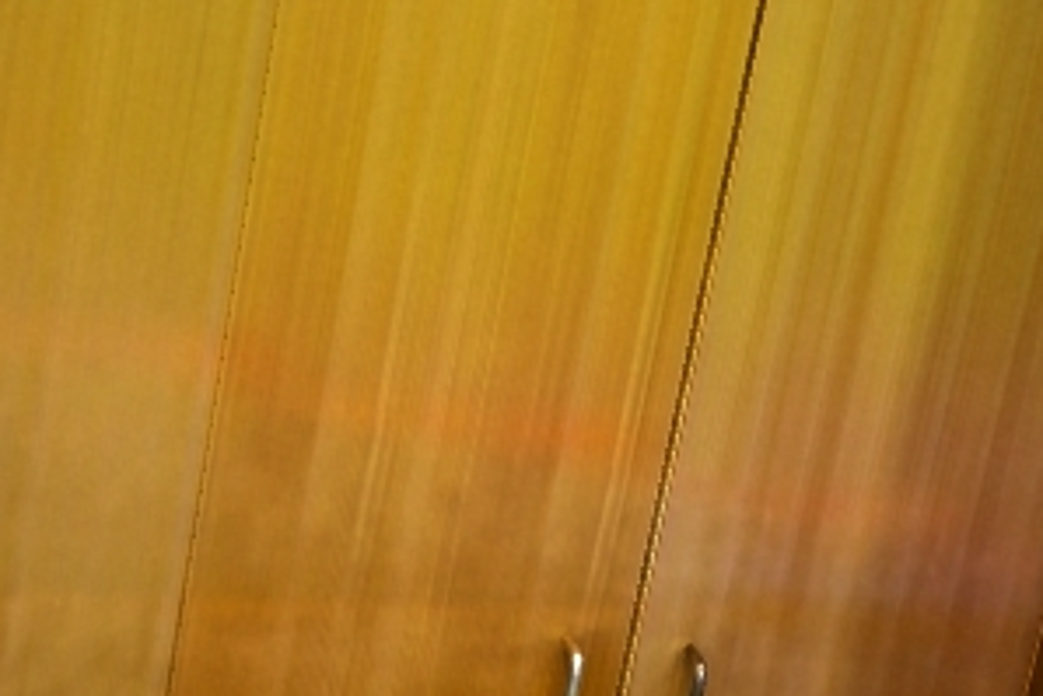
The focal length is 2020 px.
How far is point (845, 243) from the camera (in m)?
1.33
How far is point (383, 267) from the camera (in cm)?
127.2
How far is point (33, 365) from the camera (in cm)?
124.6
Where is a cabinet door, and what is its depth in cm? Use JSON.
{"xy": [435, 208], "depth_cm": 126.9}
